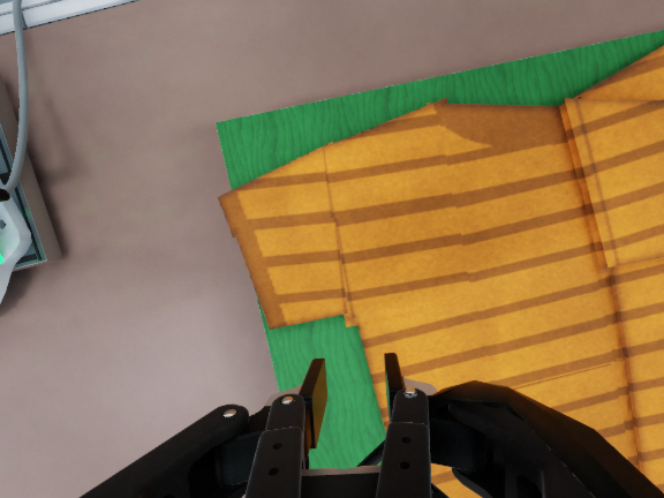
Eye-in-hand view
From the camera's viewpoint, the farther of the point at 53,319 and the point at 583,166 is the point at 53,319.
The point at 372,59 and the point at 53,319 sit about 37.8 centimeters from each other.
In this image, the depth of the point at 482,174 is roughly 20.5 centimeters.
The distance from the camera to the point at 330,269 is 22.0 centimeters.
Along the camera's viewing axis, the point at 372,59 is 28.2 centimeters out.
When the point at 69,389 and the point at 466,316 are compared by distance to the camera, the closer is the point at 466,316.
